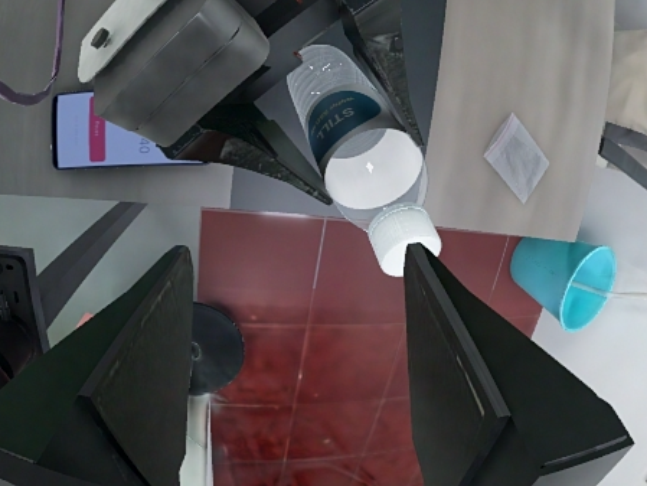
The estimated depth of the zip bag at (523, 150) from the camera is 40.5cm.
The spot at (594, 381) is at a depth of 125.6cm.
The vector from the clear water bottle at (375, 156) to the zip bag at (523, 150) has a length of 32.0cm.
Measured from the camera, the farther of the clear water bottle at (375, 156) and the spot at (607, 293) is the spot at (607, 293).
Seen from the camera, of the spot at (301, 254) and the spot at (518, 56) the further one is the spot at (301, 254).
